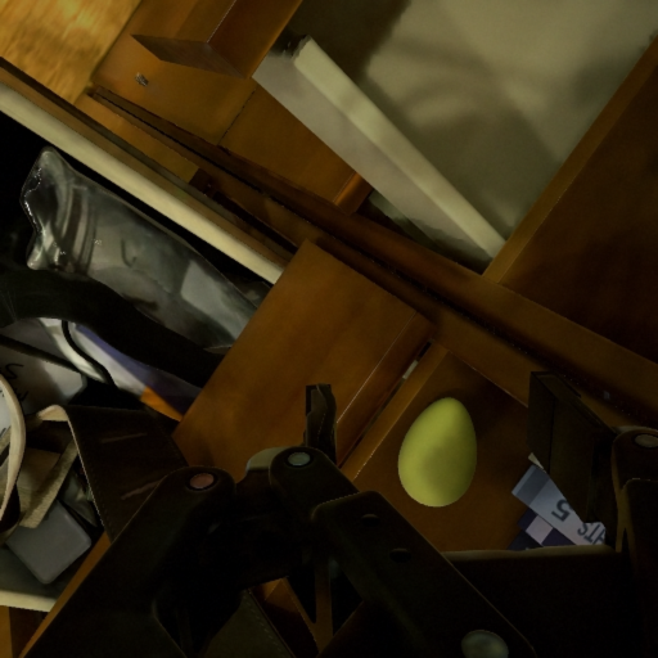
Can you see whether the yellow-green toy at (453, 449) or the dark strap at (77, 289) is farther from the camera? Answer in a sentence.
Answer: Of the yellow-green toy at (453, 449) and the dark strap at (77, 289), the one with the larger depth is the dark strap.
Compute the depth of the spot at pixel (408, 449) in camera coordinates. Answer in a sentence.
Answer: The picture puts the spot at pixel (408, 449) at a depth of 28.8 centimeters.
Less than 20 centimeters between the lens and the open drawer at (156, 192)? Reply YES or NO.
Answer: NO.
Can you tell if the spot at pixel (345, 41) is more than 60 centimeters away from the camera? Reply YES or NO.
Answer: NO.
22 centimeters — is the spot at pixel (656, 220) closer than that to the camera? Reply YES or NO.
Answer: NO.
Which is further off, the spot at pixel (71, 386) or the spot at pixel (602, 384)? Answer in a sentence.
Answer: Out of the spot at pixel (71, 386) and the spot at pixel (602, 384), the one further from the camera is the spot at pixel (71, 386).
